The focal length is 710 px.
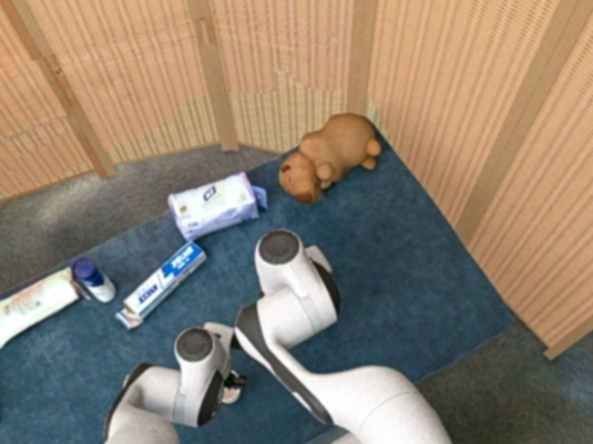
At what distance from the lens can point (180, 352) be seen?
4.179 ft

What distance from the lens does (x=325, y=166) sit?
1811 millimetres

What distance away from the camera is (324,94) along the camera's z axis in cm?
233.5

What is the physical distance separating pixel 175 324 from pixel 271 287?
62.3 centimetres

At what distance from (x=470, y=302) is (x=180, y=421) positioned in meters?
0.818

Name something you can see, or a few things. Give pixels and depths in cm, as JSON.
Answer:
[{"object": "cream flat packet", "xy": [3, 329], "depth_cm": 175.1}, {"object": "light purple wipes pack", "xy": [200, 214], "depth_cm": 177.7}, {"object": "brown capybara plush", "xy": [344, 140], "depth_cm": 183.1}]

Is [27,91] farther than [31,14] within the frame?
Yes

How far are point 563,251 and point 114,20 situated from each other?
1.445 metres

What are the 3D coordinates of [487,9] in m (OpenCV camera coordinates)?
(0.418, -0.467, 1.597)

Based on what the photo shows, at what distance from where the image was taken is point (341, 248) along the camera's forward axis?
6.015 feet

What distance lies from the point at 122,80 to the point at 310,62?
24.95 inches

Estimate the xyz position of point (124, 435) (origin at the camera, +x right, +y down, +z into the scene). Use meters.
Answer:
(-0.253, 0.315, 1.021)

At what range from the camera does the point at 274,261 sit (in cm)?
113.9

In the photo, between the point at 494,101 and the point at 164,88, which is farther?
the point at 164,88

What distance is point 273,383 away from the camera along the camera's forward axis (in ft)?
5.547

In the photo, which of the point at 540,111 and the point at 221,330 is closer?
the point at 221,330

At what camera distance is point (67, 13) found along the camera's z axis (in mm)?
2020

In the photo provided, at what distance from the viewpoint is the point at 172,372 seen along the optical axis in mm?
1309
